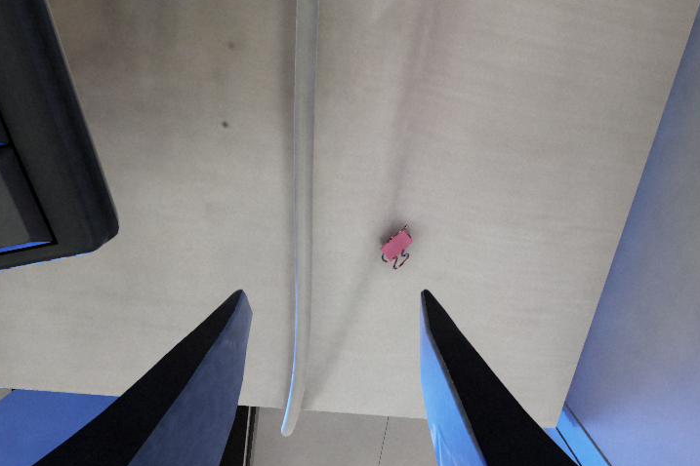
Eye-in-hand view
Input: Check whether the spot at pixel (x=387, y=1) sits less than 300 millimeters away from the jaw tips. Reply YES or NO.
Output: YES.
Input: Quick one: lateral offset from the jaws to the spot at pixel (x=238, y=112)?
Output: Left: 49 millimeters.
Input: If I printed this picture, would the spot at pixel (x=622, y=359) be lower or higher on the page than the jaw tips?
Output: Lower.
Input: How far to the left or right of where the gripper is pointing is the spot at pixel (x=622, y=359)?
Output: Right: 140 millimeters.
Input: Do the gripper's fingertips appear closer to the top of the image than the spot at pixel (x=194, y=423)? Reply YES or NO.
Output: YES.
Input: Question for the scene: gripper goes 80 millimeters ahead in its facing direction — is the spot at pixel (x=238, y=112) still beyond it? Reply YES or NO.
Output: YES.
